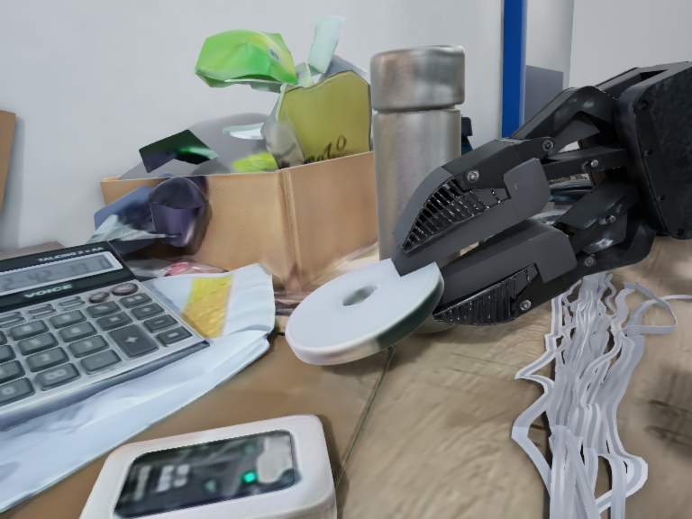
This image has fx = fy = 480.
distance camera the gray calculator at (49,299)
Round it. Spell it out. Thirty-five centimetres
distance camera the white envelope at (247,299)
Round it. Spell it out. Thirty-seven centimetres
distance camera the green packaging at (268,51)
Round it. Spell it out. Forty-three centimetres
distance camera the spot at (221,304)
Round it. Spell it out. Thirty-eight centimetres
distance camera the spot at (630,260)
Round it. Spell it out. Twenty-six centimetres
